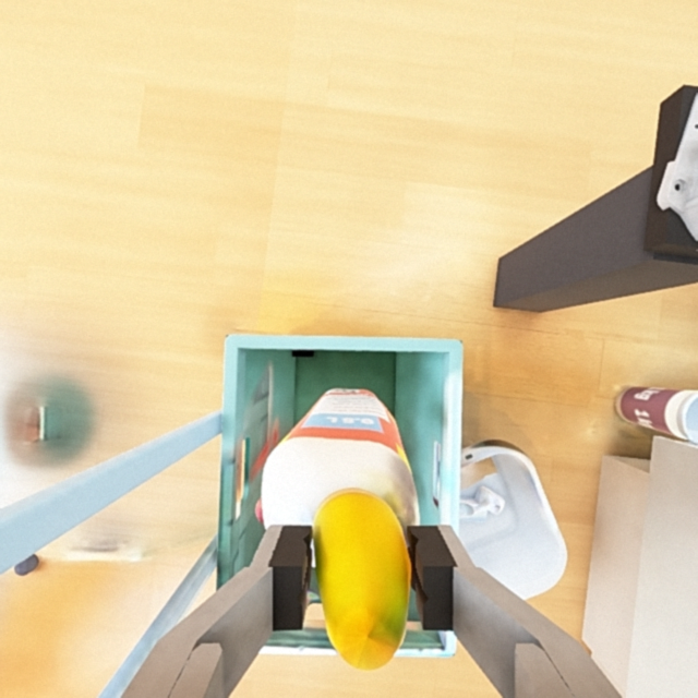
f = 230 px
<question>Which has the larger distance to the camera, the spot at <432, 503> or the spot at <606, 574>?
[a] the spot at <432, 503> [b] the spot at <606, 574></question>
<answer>b</answer>
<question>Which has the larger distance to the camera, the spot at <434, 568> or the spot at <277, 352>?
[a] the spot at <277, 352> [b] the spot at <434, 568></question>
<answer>a</answer>
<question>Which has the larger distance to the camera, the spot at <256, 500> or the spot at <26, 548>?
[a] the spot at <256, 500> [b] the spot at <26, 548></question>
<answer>a</answer>
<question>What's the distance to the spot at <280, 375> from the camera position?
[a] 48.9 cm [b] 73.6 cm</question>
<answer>a</answer>
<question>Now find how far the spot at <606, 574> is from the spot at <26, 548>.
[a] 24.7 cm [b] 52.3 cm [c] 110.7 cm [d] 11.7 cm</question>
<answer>c</answer>
